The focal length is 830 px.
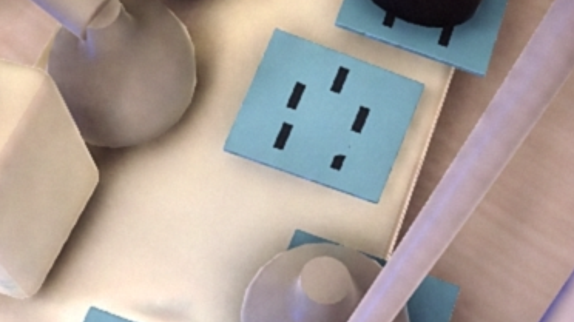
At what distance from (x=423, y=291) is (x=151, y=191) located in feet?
0.22

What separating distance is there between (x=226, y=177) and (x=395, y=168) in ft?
0.13

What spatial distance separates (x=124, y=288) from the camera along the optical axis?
0.18 meters

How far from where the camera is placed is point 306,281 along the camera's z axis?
149 millimetres

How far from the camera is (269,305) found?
0.17 meters

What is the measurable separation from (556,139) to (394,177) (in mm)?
60

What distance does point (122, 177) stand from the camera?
0.638 feet

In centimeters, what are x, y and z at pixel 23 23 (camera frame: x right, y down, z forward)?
(-7.9, -4.1, 24.9)

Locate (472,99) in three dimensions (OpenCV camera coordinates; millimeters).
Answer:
(51, -17, 233)

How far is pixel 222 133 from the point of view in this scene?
19.9 centimetres

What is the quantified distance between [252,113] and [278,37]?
21 mm

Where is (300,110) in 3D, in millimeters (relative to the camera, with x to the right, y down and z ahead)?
(3, -12, 197)

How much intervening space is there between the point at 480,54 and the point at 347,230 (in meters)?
0.06

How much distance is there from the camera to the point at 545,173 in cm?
22.3

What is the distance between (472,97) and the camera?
0.23 m

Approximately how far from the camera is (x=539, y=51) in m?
0.09

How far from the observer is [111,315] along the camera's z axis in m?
0.18
